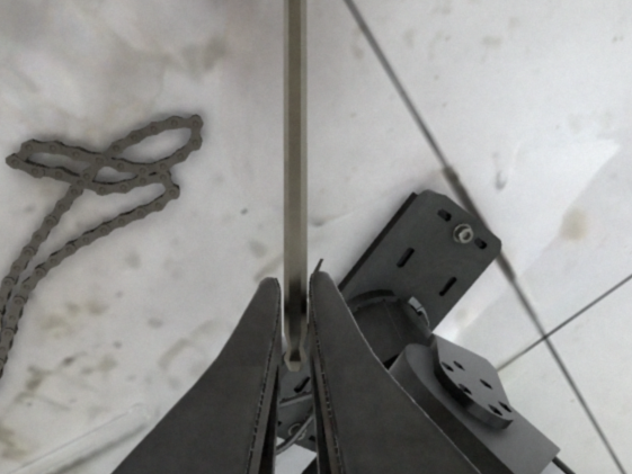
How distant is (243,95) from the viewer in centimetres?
24.4

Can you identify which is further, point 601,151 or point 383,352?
point 601,151

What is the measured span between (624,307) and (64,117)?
433 millimetres

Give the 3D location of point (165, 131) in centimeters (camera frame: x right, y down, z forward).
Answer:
(-8.5, -5.9, 24.2)

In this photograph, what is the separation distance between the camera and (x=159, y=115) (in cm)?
23.8

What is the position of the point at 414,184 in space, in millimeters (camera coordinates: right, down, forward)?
(64, -35, 288)

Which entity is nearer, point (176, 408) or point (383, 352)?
point (176, 408)

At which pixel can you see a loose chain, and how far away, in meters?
(7, 340), 0.260 meters

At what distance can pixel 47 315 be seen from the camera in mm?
266

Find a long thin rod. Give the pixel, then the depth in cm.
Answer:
(299, 92), 10.4 cm

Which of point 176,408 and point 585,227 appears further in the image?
point 585,227

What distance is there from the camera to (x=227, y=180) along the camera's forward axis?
26.0cm

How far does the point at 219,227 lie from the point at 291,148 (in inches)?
6.91

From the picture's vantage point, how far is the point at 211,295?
0.286 m

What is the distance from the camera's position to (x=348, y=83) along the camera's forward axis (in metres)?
0.255

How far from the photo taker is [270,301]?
0.088 metres

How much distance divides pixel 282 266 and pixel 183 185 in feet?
0.270

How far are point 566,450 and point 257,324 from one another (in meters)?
0.467

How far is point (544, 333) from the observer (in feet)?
1.197
